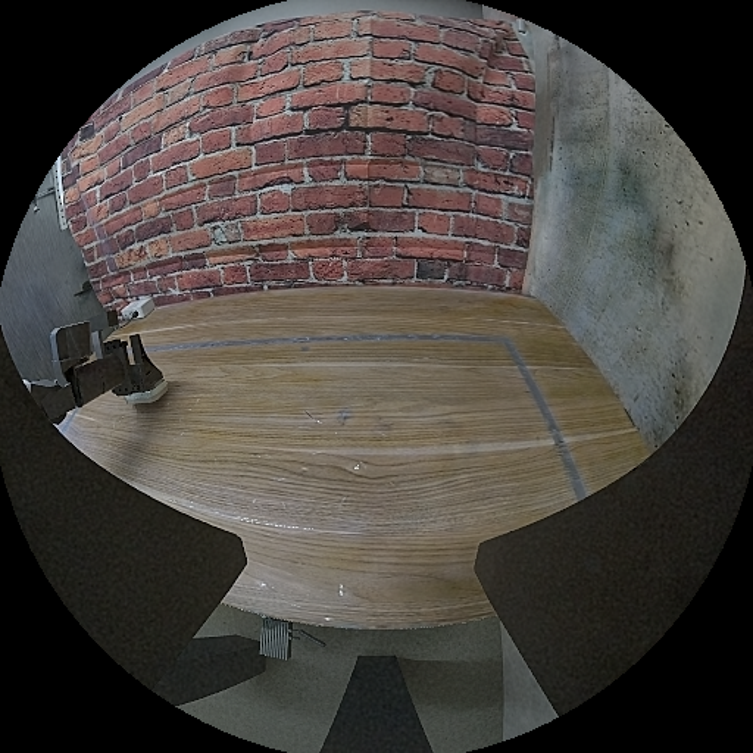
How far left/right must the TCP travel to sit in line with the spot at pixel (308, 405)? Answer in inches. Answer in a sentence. Lining my fingers up with the spot at pixel (308, 405) takes a sideways move of 3.9 in to the left.
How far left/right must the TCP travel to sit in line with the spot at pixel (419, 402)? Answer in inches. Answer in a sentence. Lining my fingers up with the spot at pixel (419, 402) takes a sideways move of 2.8 in to the right.
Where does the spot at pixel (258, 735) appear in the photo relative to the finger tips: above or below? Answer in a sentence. The spot at pixel (258, 735) appears below the finger tips in the photo.
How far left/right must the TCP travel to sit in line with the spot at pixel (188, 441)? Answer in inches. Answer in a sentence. Lining my fingers up with the spot at pixel (188, 441) takes a sideways move of 11.3 in to the left.
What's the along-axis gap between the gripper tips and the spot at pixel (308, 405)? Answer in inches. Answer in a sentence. In the pointing direction, the distance still to close between the jaws and the spot at pixel (308, 405) is 13.0 in.
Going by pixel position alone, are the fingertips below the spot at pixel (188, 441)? Yes.
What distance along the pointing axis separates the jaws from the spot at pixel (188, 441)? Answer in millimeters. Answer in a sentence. In the pointing direction, the distance still to close between the jaws and the spot at pixel (188, 441) is 268 mm.
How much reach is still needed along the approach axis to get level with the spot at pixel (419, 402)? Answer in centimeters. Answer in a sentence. For the fingertips to be even with the spot at pixel (419, 402), the arm must advance 33.5 cm.
